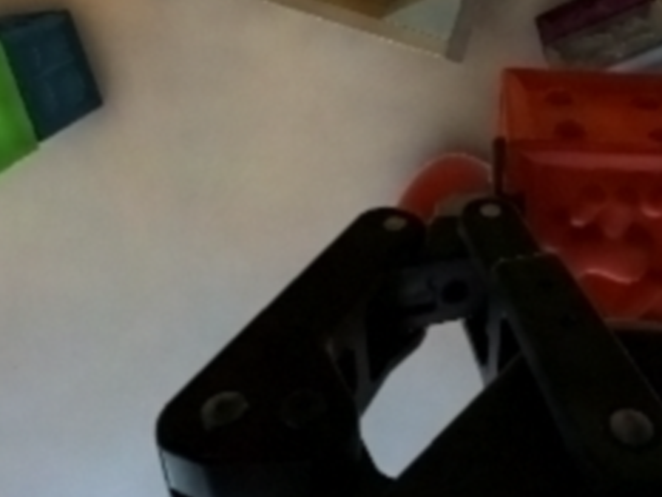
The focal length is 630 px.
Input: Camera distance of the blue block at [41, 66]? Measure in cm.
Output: 34 cm
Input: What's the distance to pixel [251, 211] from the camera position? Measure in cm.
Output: 40 cm
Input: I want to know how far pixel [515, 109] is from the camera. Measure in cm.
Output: 14 cm
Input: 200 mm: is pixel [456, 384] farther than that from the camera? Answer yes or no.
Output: yes
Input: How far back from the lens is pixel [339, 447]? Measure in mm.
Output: 82 mm
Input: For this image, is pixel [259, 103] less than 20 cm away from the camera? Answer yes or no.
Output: no
